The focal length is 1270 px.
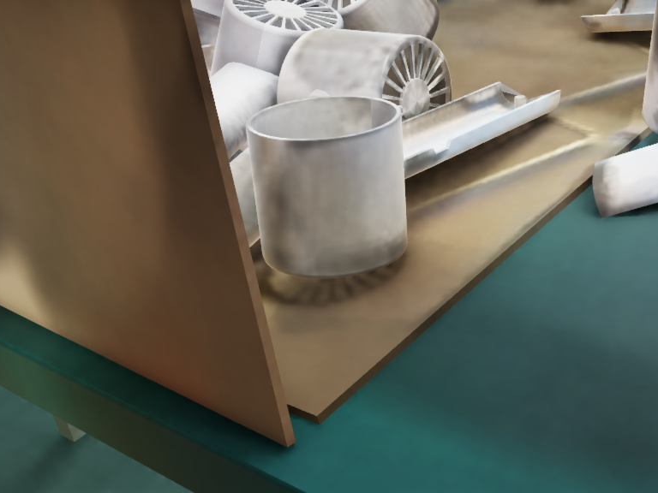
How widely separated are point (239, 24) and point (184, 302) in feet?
0.64

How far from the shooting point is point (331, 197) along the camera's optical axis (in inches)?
17.63

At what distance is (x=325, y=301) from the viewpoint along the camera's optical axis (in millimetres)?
467

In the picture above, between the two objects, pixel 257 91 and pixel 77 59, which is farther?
pixel 257 91

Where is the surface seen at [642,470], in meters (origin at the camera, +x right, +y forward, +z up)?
(0.087, 0.353, -0.062)

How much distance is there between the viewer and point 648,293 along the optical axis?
0.43 m

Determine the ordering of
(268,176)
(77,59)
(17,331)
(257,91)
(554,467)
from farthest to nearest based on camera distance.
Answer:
(257,91), (17,331), (268,176), (77,59), (554,467)

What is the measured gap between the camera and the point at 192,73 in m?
0.35

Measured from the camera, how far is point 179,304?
1.349ft

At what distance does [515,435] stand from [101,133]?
0.516ft

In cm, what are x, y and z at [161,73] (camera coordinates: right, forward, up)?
(-4.7, 36.0, 4.9)

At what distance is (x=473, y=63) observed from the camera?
0.64 metres

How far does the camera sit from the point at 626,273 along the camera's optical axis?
442 millimetres

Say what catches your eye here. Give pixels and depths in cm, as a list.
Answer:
- white housing [327,169]: 44.4 cm

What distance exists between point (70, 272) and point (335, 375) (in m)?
0.11

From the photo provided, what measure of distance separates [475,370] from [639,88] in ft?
0.68

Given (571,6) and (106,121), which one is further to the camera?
(571,6)

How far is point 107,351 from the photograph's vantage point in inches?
18.52
